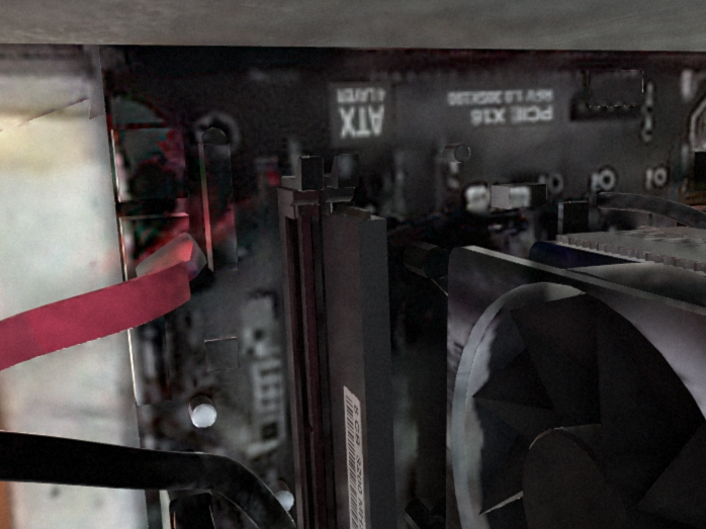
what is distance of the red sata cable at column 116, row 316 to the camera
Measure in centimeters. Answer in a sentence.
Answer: The red sata cable at column 116, row 316 sits about 13.0cm away.
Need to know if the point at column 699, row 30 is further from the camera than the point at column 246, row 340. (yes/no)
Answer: No
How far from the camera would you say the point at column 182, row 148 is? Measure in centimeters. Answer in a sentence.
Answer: That's 16.1cm.
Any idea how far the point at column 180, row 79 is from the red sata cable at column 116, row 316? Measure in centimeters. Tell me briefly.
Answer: Roughly 6.5cm.
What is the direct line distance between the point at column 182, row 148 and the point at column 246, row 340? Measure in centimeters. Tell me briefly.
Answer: approx 5.2cm
